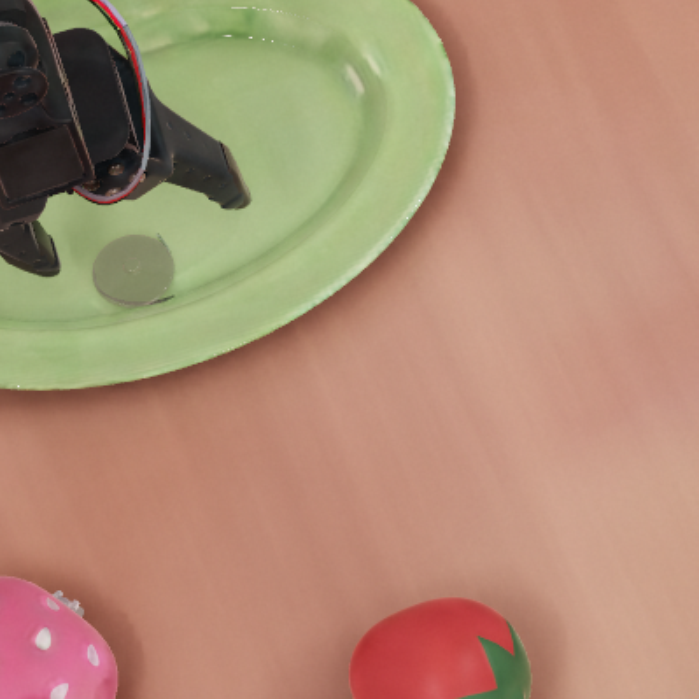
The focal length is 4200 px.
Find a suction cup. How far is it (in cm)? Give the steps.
Pixel: (142, 270)
Opposite edges: (93, 273), (174, 268)
Apparent size = sqrt((174 - 93)^2 + (273 - 268)^2) = 81 px
True size ≈ 2.7 cm
Depth = focal length * true size / apparent size = 4200 * 2.7 / 81 = 140.0 cm
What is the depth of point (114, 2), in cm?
143.8
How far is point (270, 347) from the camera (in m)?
1.383
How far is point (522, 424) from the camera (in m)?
1.358
